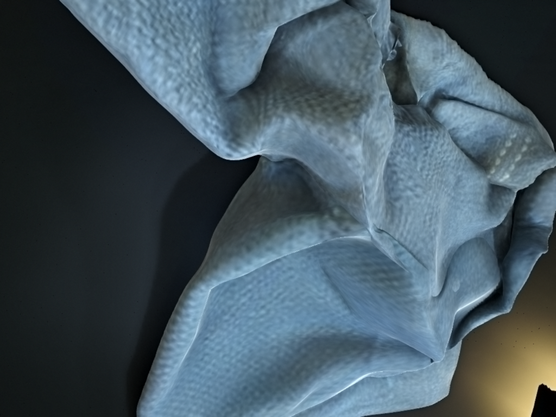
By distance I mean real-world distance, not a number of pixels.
### What is the direct line distance between pixel (82, 203) and pixel (167, 297)?
Taking depth into account, pixel (82, 203) and pixel (167, 297) are 70 mm apart.

### how far apart pixel (468, 98) and pixel (144, 335)
Measured in 3D, the distance from pixel (468, 98) to pixel (144, 335) is 226 mm.

### If you stretched a string from pixel (365, 249) straight to pixel (485, 62), how long would it be?
The estimated distance from pixel (485, 62) to pixel (365, 249) is 134 mm.

### What distance is pixel (82, 203) from the camera at?
The image puts pixel (82, 203) at a depth of 250 mm.

### Which of pixel (144, 335) and pixel (365, 249) is at the front, depth-wise?
Depth-wise, of pixel (144, 335) and pixel (365, 249), the nearer is pixel (365, 249).

### Tell me the distance from the viewpoint to pixel (485, 62).
The image puts pixel (485, 62) at a depth of 283 mm.

### How far back from the lens is pixel (167, 297)?
The image puts pixel (167, 297) at a depth of 280 mm.

### Please report the distance between the lens and pixel (105, 312).
The distance from the camera to pixel (105, 312) is 273 mm.

